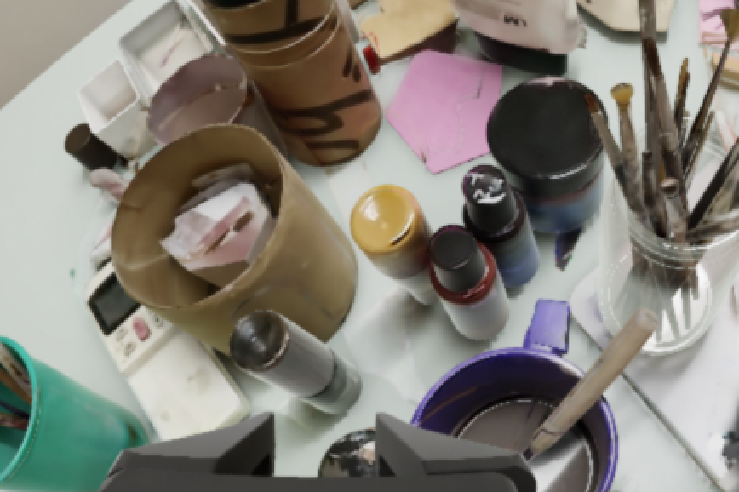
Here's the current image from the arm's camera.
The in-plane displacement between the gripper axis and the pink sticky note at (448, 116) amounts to 81 mm right and 81 mm up.
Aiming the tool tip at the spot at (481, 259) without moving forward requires 71 mm right and 20 mm up.
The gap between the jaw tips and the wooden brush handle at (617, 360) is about 109 mm.
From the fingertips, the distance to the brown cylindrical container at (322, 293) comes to 181 mm.
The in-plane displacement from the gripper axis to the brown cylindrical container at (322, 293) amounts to 3 mm left and 15 mm down.
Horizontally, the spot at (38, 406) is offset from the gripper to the left.
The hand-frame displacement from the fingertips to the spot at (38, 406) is 142 mm left, 51 mm down and 99 mm forward.
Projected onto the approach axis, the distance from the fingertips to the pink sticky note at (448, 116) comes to 269 mm.
